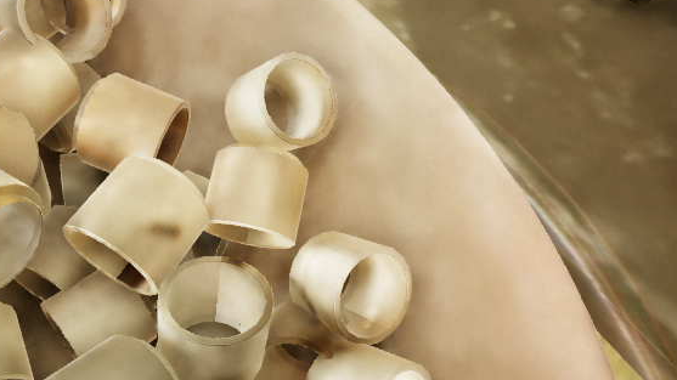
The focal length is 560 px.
Q1. how far away is the spot at (x=212, y=191) from the camera in this shot
Tell me briefly.
A1. About 14.3 centimetres.

Q2. If I'm looking through this camera, how far away is the spot at (x=282, y=68)? Tell me briefly.
A2. Around 16.4 centimetres.

Q3. From the camera, how far is the spot at (x=10, y=54)? Answer in a sentence.
A3. Its depth is about 13.8 centimetres.

Q4. Which sits closer to the camera, the spot at (x=388, y=227) or the spot at (x=345, y=273), in this frame? Answer in a sentence.
A4. The spot at (x=345, y=273) is closest.

Q5. How far apart, point to point, are the spot at (x=212, y=191) and the spot at (x=10, y=54)? Tell me briefly.
A5. Roughly 6.2 centimetres in a straight line.

Q6. Report the depth value at the spot at (x=412, y=244). Tell me briefly.
A6. Looks like 15.6 centimetres.

